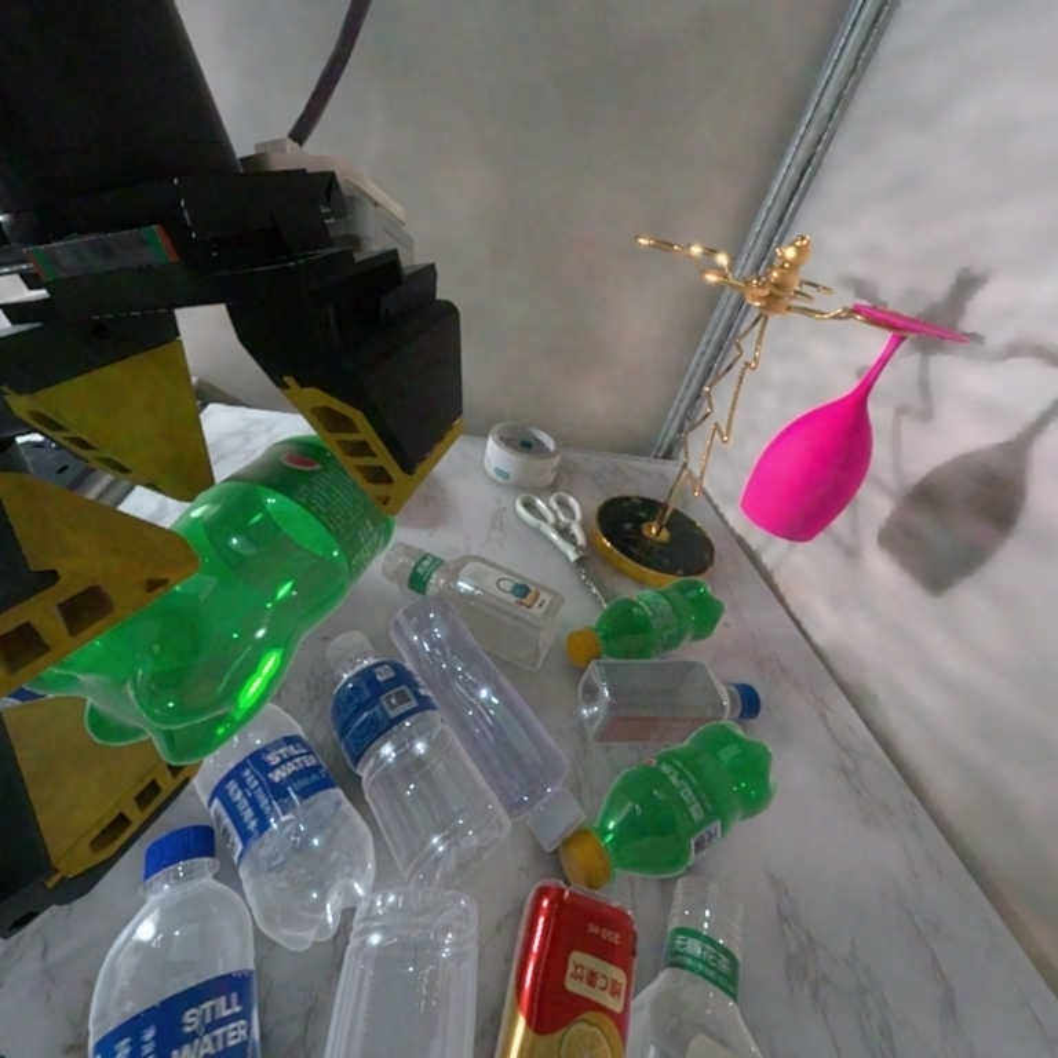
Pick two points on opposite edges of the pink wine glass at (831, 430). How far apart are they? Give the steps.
True span ≈ 6.1 cm
Opposite edges: (811, 410), (869, 468)
Apparent span = √((869 − 811)² + (468 − 410)²) = 82 px
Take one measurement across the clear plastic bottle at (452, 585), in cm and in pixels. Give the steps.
True span ≈ 16.2 cm
Opposite edges: (388, 553), (553, 635)
Apparent span = √((553 − 388)² + (635 − 553)²) = 184 px
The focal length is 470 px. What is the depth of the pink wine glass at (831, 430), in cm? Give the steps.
Distance = focal length × true span ÷ apparent span = 470 × 6.1 ÷ 82 = 35.0 cm
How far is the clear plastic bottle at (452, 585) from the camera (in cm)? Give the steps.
Distance = focal length × true span ÷ apparent span = 470 × 16.2 ÷ 184 = 41.4 cm
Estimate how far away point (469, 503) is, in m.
0.569
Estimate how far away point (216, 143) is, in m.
0.118
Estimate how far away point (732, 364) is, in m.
0.464
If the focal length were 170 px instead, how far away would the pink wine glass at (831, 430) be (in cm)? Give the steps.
Distance = focal length × true span ÷ apparent span = 170 × 6.1 ÷ 82 = 12.6 cm
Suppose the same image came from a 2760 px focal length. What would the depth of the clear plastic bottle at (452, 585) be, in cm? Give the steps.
Distance = focal length × true span ÷ apparent span = 2760 × 16.2 ÷ 184 = 243.0 cm
